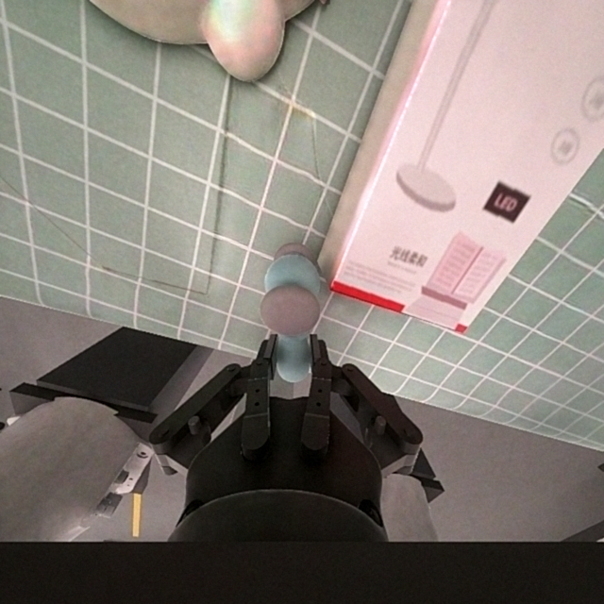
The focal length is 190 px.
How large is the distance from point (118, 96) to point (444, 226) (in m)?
0.243

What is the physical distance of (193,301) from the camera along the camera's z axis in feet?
0.690

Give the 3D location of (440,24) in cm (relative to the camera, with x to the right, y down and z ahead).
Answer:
(5.4, -10.8, 7.6)

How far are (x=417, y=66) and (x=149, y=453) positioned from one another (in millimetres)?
478

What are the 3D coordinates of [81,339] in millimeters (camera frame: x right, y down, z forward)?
(-1166, 197, 1031)

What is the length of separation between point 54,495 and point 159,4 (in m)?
0.418

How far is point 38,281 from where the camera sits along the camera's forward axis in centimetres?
20.0

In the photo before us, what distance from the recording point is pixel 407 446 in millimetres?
91

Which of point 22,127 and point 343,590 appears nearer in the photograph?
point 343,590

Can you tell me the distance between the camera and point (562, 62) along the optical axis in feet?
0.264

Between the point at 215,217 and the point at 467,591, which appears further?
the point at 215,217

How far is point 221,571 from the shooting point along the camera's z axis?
18 millimetres

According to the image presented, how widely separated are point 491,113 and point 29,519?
1.511 feet

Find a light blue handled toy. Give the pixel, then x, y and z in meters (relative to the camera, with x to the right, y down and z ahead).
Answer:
(294, 289), at (-0.004, -0.006, 0.097)

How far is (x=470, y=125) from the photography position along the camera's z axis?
0.088m

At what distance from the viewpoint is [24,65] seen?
137mm

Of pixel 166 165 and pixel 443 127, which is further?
pixel 166 165

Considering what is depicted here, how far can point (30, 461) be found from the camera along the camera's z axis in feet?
0.669
